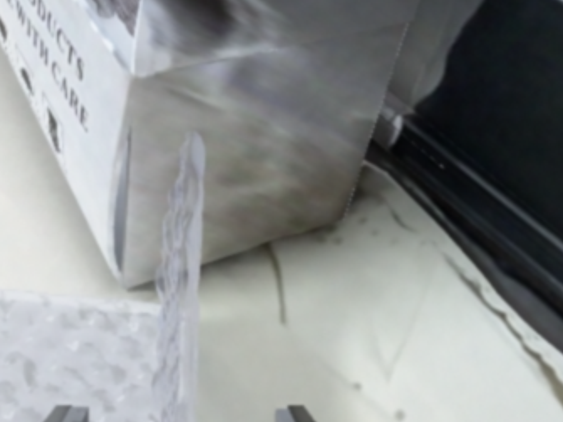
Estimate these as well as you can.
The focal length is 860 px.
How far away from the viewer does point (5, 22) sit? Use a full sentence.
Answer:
From the viewpoint of this photo, point (5, 22) is 12.4 inches away.
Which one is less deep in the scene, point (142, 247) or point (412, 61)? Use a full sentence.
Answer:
Of point (142, 247) and point (412, 61), the lower depth value goes to point (142, 247).
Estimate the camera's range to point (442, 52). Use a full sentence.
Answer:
The distance between the camera and point (442, 52) comes out to 13.6 inches.
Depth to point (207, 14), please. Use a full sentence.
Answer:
The picture puts point (207, 14) at a depth of 8.8 inches.
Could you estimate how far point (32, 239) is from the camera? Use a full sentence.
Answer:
The distance between the lens and point (32, 239) is 11.9 inches.
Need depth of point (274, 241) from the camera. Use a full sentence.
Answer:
Relative to the camera, point (274, 241) sits at a depth of 12.7 inches.
